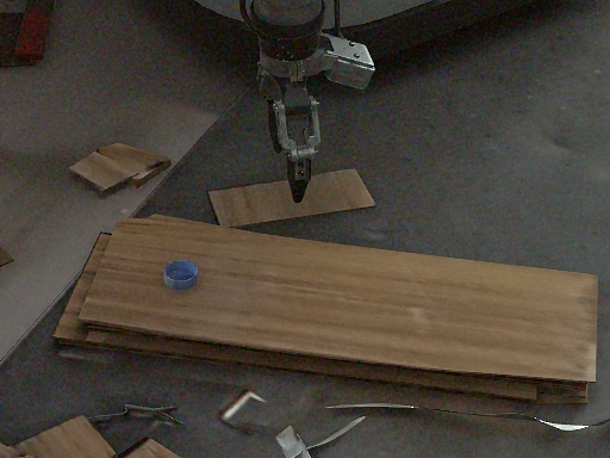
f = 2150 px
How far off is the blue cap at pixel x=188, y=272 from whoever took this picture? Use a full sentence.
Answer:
The blue cap at pixel x=188, y=272 sits 1.97m from the camera.
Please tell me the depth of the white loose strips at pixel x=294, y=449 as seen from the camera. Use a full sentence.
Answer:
The white loose strips at pixel x=294, y=449 sits 1.83m from the camera.
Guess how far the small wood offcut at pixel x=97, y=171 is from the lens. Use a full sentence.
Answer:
Relative to the camera, the small wood offcut at pixel x=97, y=171 sits at a depth of 2.13m.
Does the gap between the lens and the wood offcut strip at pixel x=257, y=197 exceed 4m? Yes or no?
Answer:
no
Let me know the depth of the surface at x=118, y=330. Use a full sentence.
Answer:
The estimated depth of the surface at x=118, y=330 from the camera is 1.93m.
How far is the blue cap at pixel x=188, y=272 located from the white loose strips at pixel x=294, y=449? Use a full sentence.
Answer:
distance from the blue cap at pixel x=188, y=272 to the white loose strips at pixel x=294, y=449 is roughly 0.23m
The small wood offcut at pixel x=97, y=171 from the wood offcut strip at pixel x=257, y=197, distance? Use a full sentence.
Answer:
A string stretched from the small wood offcut at pixel x=97, y=171 to the wood offcut strip at pixel x=257, y=197 would measure 0.16m.
